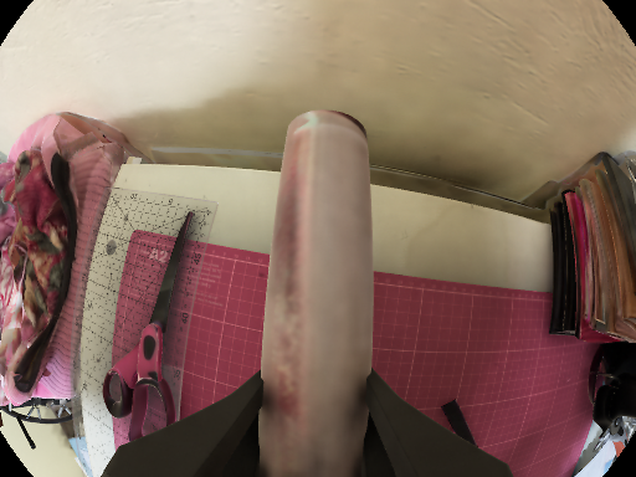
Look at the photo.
- Would the gripper still be short of the pink scissors near (x=142, y=354) after advancing 0.1 metres in the direction it points?
A: Yes B: No
- B: No
- gripper pushed 0.04 metres where it points... still short of the folded pink sheet near (x=594, y=324)?
A: Yes B: No
- B: No
- How far should the end effector advance along its axis to be level with the folded magenta sheet near (x=580, y=266)?
A: 0.031 metres B: 0.062 metres C: 0.123 metres D: 0.246 metres
- B: 0.062 metres
- What left/right and up/down correction puts the pink scissors near (x=142, y=354) dead ahead of the jaws?
A: left 0.142 metres; up 0.047 metres B: right 0.142 metres; down 0.047 metres C: right 0.142 metres; up 0.047 metres D: left 0.142 metres; down 0.047 metres
- D: left 0.142 metres; down 0.047 metres
- Given the wrist camera frame, should the end effector be moved up or down to point directly at the folded pink sheet near (x=594, y=324)?
A: down B: up
- A: down
